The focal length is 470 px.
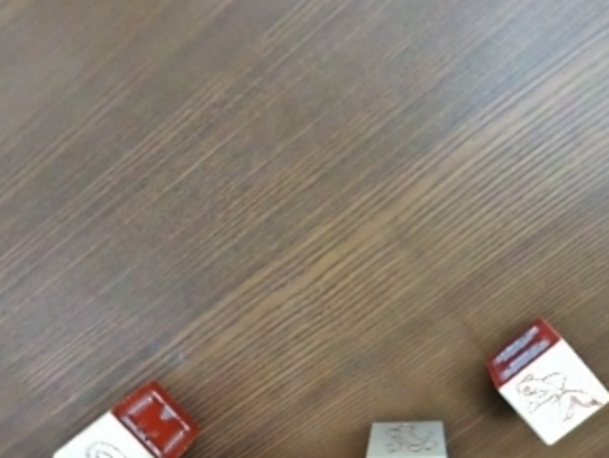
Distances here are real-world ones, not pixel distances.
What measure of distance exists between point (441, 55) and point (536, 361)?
0.381 feet

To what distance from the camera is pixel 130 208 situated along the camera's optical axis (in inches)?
8.21

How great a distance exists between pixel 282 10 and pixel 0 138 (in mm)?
117

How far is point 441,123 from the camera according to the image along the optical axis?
0.583 feet

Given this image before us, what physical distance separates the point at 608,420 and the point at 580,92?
5.29 inches

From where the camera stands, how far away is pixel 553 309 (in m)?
0.172

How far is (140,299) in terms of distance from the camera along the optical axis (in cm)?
21.1

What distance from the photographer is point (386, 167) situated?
7.24 inches

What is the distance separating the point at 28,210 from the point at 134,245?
1.65 inches

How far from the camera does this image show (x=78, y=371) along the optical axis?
22.1 cm

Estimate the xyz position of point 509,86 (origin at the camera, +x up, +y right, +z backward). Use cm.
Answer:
(5.2, 7.7, -17.1)

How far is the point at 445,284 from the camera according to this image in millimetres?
182

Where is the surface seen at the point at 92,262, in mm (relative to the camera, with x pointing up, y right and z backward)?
(-16, -80, -214)

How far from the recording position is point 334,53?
185 mm

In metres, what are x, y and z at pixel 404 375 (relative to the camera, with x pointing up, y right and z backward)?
(-0.062, 0.043, -0.189)

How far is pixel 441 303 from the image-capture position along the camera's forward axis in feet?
0.600

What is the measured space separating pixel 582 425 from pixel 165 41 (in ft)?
0.732

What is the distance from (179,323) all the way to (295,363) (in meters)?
0.050
